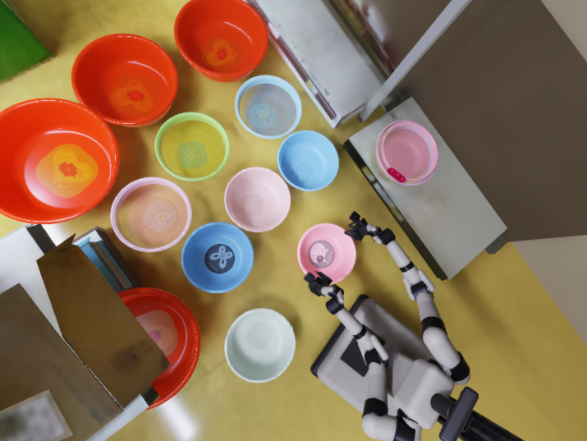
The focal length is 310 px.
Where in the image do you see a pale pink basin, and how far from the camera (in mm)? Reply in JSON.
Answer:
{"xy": [264, 194], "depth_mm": 1774}

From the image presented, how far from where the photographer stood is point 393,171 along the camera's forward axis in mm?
1643

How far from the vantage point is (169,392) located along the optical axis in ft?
4.250

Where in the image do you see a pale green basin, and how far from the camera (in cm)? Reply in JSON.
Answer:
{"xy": [253, 358], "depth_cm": 163.8}

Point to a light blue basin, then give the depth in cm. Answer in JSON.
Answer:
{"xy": [313, 151], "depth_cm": 186.1}

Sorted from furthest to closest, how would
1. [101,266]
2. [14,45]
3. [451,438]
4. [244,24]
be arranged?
[244,24]
[14,45]
[101,266]
[451,438]

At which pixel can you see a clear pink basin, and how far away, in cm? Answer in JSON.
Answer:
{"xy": [140, 213], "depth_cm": 164.0}

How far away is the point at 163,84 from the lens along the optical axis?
1.759 metres

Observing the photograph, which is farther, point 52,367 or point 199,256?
point 199,256

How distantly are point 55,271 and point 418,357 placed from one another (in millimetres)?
1605

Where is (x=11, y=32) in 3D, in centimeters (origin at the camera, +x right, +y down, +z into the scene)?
(-129.3, -86.3, 143.4)

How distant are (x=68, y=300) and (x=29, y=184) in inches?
34.74

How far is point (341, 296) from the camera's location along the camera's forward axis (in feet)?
4.428

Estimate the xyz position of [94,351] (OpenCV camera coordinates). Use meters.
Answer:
(-0.675, 0.446, 1.071)

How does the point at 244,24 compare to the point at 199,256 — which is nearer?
the point at 199,256

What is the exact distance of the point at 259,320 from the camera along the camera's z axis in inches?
65.76

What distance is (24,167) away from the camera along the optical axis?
1.572m

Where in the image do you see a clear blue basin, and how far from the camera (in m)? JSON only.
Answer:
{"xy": [269, 103], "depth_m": 1.857}

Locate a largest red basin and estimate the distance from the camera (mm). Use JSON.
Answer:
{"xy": [17, 169], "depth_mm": 1558}

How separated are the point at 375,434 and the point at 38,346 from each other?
117.7cm

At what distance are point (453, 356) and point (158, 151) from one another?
157.9 centimetres

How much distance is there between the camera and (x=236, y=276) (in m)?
1.662

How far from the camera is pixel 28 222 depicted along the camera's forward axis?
4.533ft
